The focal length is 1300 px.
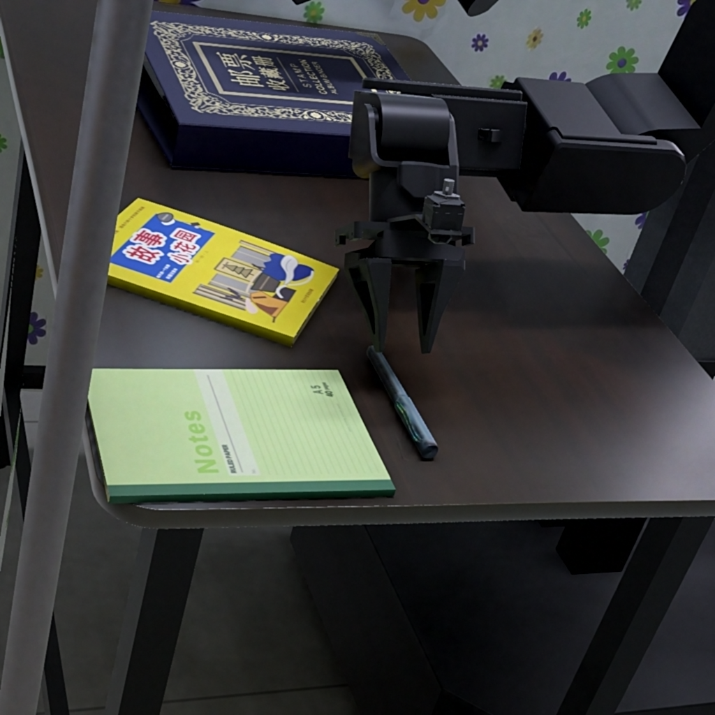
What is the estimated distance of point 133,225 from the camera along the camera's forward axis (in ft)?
3.89

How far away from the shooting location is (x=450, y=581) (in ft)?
5.46

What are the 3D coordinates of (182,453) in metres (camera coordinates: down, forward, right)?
(0.069, 0.937, -0.126)

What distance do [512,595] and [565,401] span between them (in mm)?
595

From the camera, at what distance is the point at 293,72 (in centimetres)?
146.5

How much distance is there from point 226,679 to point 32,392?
0.67 metres

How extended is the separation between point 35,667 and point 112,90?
0.38 metres

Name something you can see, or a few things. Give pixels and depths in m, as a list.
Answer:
- pen (394, 393): 1.063 m
- pale green notebook (175, 429): 0.958 m
- yellow paperback book (165, 251): 1.160 m

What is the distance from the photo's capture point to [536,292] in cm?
129.8

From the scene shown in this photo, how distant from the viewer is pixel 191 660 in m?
1.78

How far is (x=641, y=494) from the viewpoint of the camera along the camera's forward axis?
1.05 metres

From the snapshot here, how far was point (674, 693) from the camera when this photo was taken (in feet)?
5.22

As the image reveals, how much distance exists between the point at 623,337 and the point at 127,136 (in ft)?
2.50

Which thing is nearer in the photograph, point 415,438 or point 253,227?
point 415,438

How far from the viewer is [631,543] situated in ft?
5.70

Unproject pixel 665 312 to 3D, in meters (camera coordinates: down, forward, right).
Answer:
(-0.054, 1.560, 0.371)

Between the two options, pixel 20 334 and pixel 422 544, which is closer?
pixel 422 544

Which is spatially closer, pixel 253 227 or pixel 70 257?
pixel 70 257
